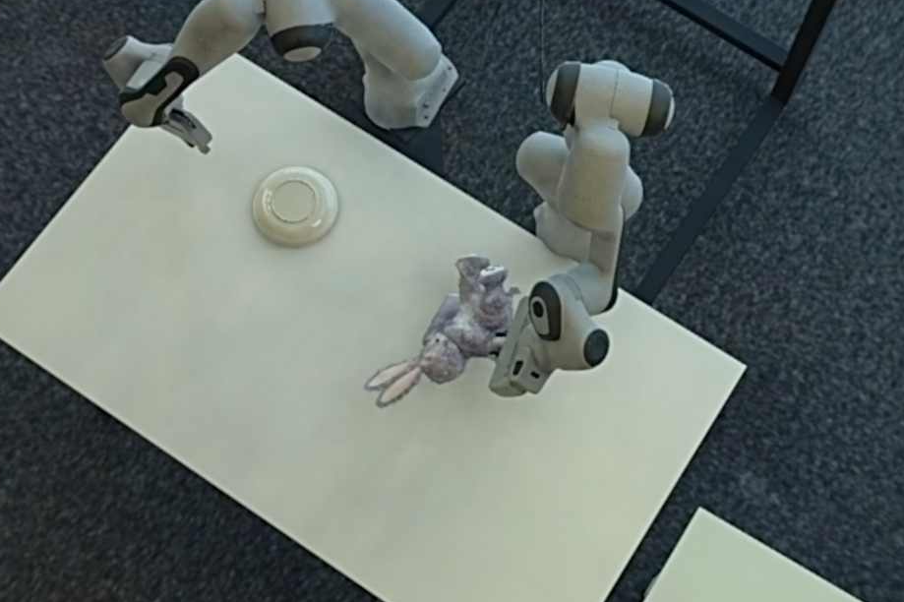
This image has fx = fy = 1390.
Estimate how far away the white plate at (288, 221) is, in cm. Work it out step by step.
Real span ≈ 17.8 cm
Edge pixels: (253, 206), (337, 206)
Apparent span = 337 − 253 = 84 px
Distance = focal length × real span ÷ apparent span = 1390 × 17.8 ÷ 84 = 294.5 cm
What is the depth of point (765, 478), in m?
3.560
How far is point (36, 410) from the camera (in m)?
3.590
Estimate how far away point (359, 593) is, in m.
3.442
